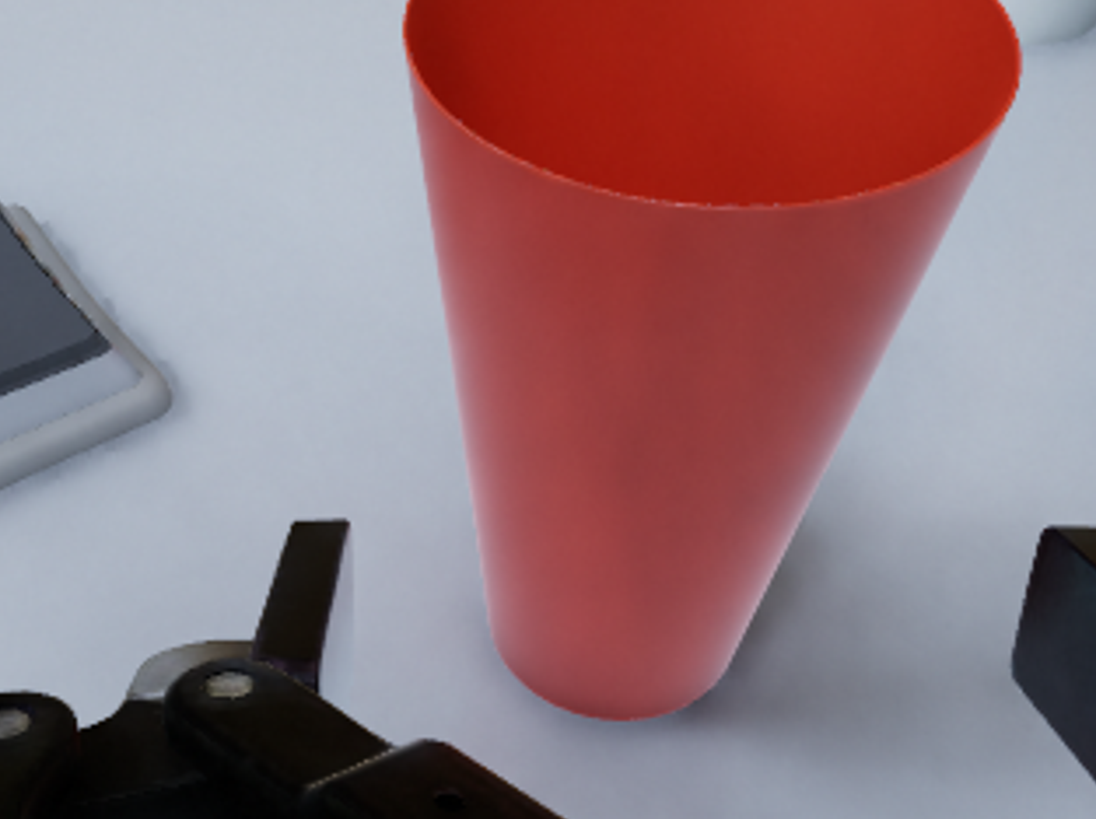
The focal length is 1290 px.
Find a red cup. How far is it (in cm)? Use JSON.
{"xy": [649, 169], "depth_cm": 25.0}
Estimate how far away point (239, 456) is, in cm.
33.7
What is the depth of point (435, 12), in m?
0.202
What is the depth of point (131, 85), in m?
0.442
